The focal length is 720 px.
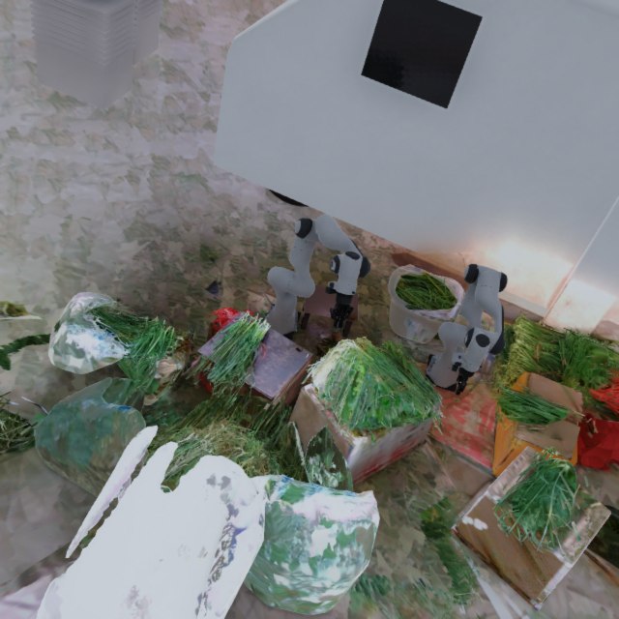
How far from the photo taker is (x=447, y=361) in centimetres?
380.4

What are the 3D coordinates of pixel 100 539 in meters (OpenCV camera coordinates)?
(-0.734, 0.805, 2.529)

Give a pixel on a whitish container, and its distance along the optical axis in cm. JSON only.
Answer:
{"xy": [409, 317], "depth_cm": 399.1}

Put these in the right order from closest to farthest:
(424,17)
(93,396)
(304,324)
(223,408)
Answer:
(93,396) → (223,408) → (424,17) → (304,324)

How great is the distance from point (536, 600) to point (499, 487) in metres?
0.51

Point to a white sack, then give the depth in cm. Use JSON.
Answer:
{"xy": [187, 540], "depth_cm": 252.8}

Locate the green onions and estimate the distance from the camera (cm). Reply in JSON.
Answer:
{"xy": [551, 482], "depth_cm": 312.0}

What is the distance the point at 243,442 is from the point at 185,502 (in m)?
0.59

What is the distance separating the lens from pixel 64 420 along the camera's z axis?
117.65 inches

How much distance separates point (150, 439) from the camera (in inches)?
108.53

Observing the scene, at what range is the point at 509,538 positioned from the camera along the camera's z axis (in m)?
3.08

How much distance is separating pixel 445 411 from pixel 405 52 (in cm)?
189.0

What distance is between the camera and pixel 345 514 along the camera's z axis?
2.65 metres

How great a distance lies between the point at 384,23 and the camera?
12.189 feet

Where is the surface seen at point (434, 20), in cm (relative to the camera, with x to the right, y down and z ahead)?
(62.9, -144.9, 362.0)

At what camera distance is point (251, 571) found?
280.2cm

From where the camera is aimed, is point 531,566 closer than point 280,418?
Yes

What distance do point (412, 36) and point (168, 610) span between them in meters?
2.90

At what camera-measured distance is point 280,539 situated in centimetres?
262.6

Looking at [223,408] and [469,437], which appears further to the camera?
[469,437]
